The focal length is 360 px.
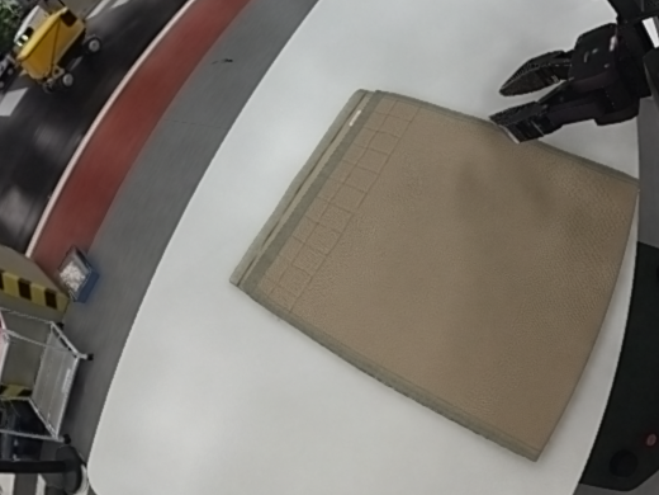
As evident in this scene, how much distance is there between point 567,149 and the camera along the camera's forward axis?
372mm

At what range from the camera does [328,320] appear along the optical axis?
0.387m

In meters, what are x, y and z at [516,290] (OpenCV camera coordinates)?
(0.189, 0.045, 0.335)

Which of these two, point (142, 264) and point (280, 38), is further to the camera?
point (280, 38)

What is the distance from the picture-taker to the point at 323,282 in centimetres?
40.4

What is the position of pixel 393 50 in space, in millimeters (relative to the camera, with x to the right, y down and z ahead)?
(100, -313, 513)

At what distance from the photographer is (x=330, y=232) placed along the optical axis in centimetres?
42.4

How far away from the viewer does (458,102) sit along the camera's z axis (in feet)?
1.453

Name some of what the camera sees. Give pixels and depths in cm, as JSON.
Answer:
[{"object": "rack", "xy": [4, 344], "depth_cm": 116.2}, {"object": "blue bin", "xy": [89, 269], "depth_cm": 166.6}]

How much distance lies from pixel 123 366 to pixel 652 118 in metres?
1.893

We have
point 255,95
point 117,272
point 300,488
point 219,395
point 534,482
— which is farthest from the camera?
point 117,272

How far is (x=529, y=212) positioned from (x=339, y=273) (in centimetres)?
22.3

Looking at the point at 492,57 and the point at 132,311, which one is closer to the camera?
the point at 492,57

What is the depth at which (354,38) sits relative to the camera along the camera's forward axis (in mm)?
550

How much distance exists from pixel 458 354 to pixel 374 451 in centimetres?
13.2

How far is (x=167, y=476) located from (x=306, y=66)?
655mm

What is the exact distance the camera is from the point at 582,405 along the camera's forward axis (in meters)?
0.280

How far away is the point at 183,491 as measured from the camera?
374 mm
